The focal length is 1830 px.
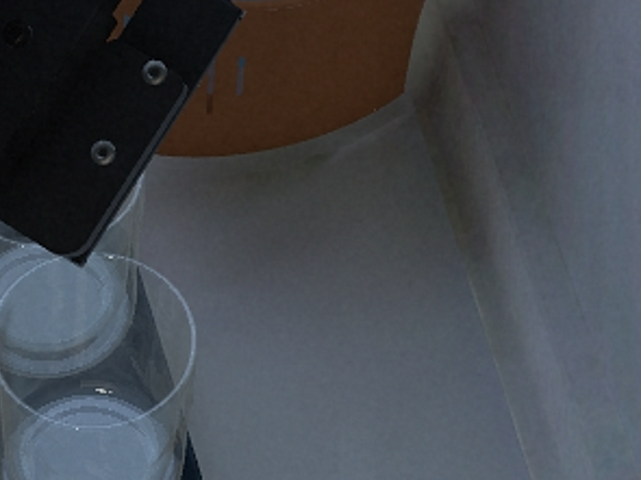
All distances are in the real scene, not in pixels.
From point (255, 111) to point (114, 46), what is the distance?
33.9cm

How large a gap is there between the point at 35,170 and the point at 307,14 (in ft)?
1.02

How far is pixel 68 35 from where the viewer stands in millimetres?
372

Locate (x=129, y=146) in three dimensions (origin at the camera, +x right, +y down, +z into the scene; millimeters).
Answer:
(-41, -20, 389)

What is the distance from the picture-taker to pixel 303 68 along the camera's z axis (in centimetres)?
71.7

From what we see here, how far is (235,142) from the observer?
0.74 meters

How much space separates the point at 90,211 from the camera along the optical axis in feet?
1.27

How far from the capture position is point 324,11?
0.69m

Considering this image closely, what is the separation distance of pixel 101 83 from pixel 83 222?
0.099ft

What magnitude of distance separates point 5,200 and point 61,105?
0.02 metres

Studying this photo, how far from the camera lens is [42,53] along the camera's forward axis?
1.220ft

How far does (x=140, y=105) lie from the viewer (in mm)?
390

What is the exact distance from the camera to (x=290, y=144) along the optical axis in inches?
29.87

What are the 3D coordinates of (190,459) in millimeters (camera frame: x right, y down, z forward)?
(-47, 78, 657)

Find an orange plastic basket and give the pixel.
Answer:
(327, 46)
